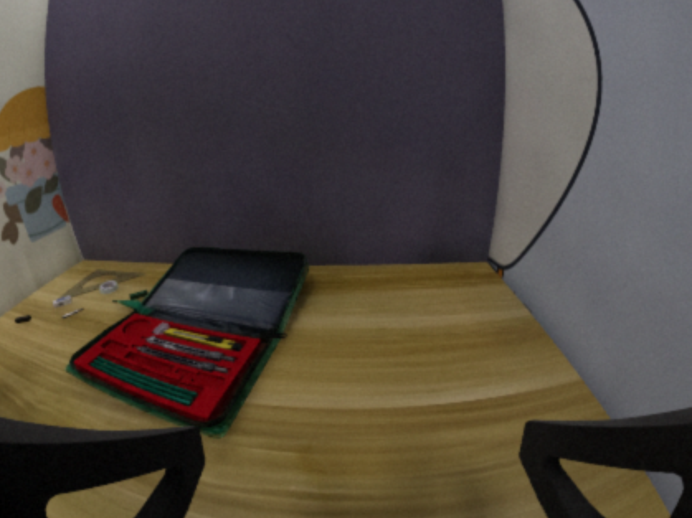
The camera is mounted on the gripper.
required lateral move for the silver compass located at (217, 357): left
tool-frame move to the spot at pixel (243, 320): 0.16m to the left, then 0.03m down, then 0.38m forward
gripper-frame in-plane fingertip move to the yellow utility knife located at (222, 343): 0.17m to the left, then 0.05m down
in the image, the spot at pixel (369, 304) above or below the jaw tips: above
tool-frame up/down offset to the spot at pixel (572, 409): 0.12m down
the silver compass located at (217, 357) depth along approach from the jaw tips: 0.29m
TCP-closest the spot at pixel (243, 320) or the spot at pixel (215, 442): the spot at pixel (215, 442)
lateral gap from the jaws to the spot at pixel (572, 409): 0.24m to the right
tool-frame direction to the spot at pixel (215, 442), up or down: down
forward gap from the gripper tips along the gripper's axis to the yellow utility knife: 0.32m
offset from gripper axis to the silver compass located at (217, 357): 0.17m to the left, then 0.06m down
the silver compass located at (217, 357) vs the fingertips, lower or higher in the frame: higher
